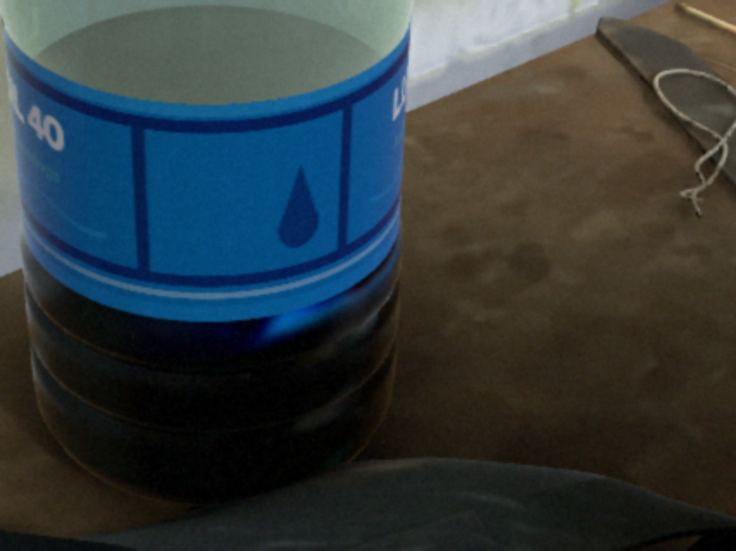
> ok so the point at (30,414) and the point at (721,24), which one is further away from the camera in this shot
The point at (721,24) is more distant.
> Please determine how far apart the point at (250,295) and the point at (721,24) are. (Unit: mm)
My estimate is 293 mm.
> How far is the point at (333,88) from me, looking through this camera, in mm?
Approximately 284 mm.
> At what distance from the camera does the point at (250,295) appear, in mm?
Roughly 304 mm from the viewpoint.
